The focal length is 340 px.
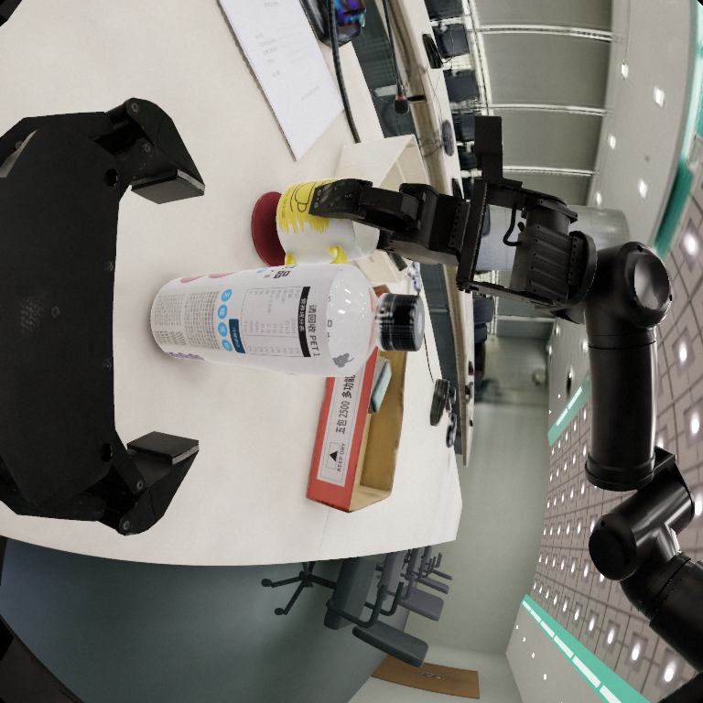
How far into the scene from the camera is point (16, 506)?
48 mm

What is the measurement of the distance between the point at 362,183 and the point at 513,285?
6.20 inches

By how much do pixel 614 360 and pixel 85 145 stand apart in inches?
14.01

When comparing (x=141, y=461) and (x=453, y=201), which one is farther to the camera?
(x=453, y=201)

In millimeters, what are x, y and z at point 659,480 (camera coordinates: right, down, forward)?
(344, 144, 249)

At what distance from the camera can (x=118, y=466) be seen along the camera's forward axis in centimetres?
8.5

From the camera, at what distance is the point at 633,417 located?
231mm

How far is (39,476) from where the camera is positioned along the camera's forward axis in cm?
4.6

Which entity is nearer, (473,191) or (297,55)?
(473,191)

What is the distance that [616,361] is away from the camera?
0.238 metres

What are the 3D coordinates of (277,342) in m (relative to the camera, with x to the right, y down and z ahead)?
(-0.039, -0.005, 0.176)

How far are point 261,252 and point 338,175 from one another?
232mm

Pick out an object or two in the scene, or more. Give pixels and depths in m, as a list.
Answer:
- white bottle (309, 324): 0.165 m
- white paper sheets (292, 81): 0.345 m
- black cable (333, 27): 0.360 m

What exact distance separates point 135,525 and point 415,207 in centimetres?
27.7

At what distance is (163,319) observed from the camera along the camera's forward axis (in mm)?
213

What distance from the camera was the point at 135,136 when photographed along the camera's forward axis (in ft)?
0.267

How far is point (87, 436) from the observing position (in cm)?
6.3

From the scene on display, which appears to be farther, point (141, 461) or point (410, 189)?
point (410, 189)
